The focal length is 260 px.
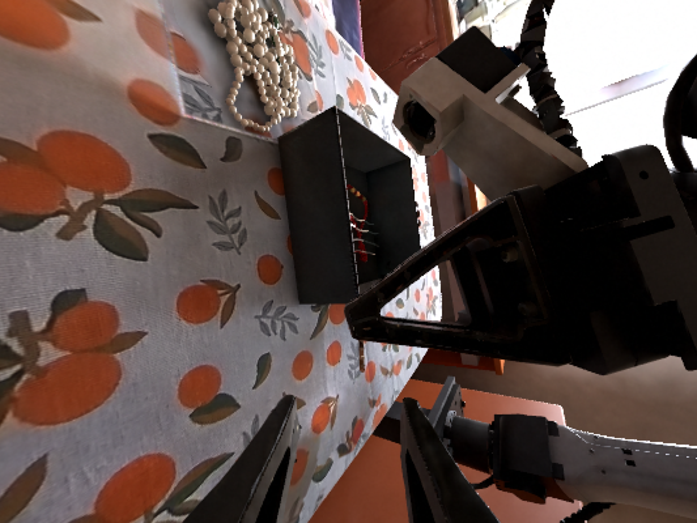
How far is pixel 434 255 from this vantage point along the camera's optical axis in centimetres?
10.2

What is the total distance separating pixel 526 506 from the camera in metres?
0.517

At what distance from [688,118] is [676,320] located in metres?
0.096

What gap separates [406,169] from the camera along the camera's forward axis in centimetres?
27.3

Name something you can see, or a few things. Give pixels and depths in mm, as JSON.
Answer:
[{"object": "white pearl strand", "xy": [221, 32], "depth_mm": 164}, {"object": "white pearl necklace", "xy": [263, 37], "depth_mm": 183}]

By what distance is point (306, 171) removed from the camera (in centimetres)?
18.5

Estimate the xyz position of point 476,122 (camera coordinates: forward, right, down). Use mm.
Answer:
(112, 57, -62)

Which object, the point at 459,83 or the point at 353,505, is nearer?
the point at 459,83

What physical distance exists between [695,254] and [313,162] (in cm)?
17.7

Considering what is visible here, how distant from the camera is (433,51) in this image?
125.7 cm

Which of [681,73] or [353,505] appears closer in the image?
[681,73]

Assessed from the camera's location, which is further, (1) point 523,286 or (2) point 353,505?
(2) point 353,505

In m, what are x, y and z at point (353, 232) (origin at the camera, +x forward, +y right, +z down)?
(0.270, 0.007, -0.032)

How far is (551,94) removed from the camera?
114 mm

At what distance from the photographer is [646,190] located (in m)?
0.069

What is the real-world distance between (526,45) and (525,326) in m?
0.134

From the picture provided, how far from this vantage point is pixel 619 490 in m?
0.251

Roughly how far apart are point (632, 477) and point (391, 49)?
1.768m
